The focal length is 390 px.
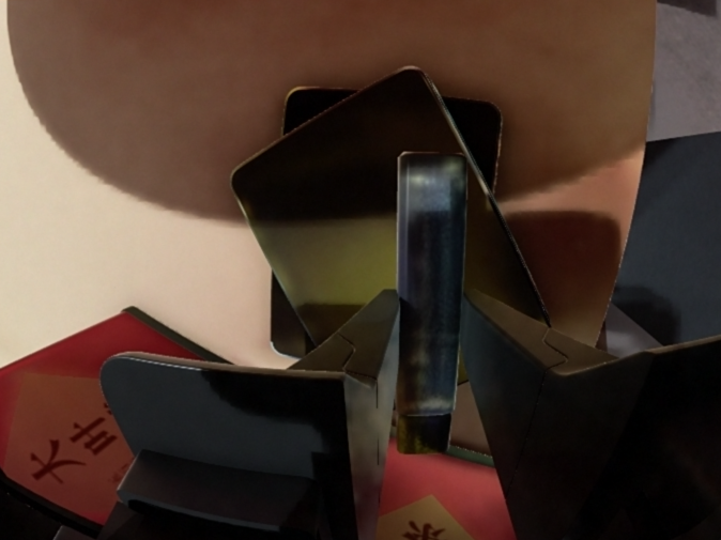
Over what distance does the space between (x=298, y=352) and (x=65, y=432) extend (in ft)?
0.367

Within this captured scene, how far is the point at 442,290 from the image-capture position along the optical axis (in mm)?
98

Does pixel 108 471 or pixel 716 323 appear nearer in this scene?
pixel 108 471

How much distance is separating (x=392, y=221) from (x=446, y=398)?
0.224ft

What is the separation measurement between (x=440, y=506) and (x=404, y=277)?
11.4 centimetres

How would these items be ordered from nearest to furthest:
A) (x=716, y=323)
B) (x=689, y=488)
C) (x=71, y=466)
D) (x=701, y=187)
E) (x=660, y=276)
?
(x=689, y=488) < (x=71, y=466) < (x=716, y=323) < (x=701, y=187) < (x=660, y=276)

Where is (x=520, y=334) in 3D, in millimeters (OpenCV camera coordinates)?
(30, 13, 71)

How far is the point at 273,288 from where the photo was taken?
17.6 centimetres

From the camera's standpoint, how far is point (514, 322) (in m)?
0.077

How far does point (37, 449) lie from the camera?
0.329 feet

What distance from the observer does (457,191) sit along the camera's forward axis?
0.092m

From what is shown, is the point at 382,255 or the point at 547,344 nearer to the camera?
the point at 547,344

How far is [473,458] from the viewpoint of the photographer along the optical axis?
18.2 centimetres

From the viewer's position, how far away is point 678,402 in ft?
0.115

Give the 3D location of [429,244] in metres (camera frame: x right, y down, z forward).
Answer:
(0.017, -0.006, 0.095)

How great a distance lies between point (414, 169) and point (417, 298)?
3.3cm

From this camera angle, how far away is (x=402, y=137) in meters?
0.137
